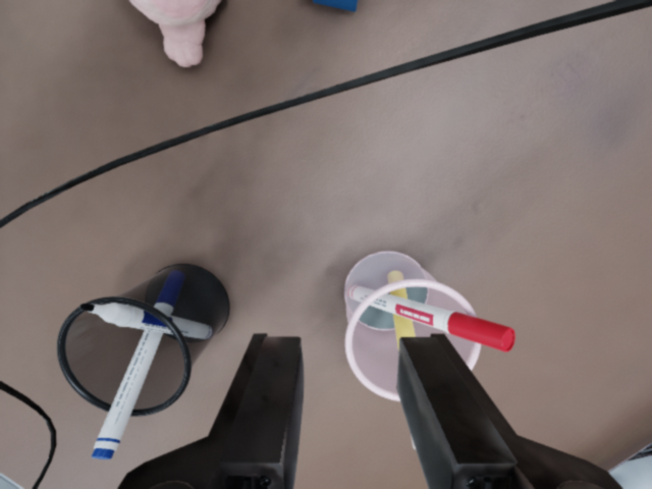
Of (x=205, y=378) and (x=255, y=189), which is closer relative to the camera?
(x=255, y=189)

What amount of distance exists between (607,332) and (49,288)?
0.547 metres

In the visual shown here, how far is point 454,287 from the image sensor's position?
297 mm

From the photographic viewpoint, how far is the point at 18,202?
286mm

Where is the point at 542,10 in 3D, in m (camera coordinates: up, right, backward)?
(0.183, 0.169, -0.244)

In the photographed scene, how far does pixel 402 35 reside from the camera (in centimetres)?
25.0

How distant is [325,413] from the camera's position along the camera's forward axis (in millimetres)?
332

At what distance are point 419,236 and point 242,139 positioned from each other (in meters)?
0.179

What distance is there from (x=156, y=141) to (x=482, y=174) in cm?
28.5

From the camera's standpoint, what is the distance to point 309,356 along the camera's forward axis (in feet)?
1.039

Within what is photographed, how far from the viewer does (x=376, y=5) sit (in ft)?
0.804

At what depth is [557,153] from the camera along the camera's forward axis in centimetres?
26.8

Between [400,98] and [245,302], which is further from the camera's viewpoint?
[245,302]

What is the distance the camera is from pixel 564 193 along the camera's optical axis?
0.276 m

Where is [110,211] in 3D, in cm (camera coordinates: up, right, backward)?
(3.0, -19.7, -28.6)

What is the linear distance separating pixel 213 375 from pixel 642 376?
1.431ft
